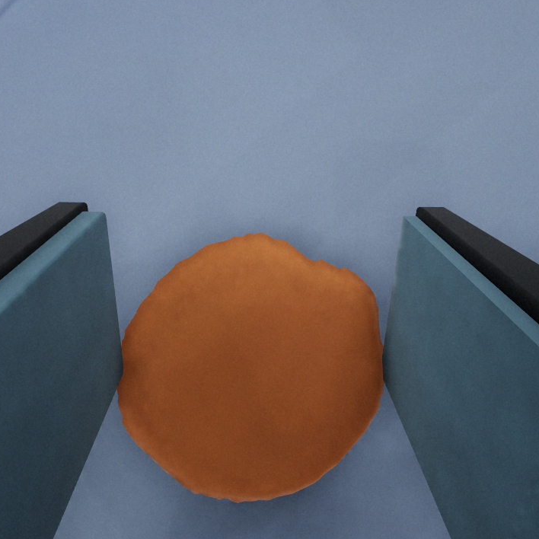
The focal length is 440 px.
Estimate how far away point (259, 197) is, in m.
0.12
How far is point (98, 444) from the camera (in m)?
0.11
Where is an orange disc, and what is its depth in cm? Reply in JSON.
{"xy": [273, 406], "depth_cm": 7.0}
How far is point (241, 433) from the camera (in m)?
0.07
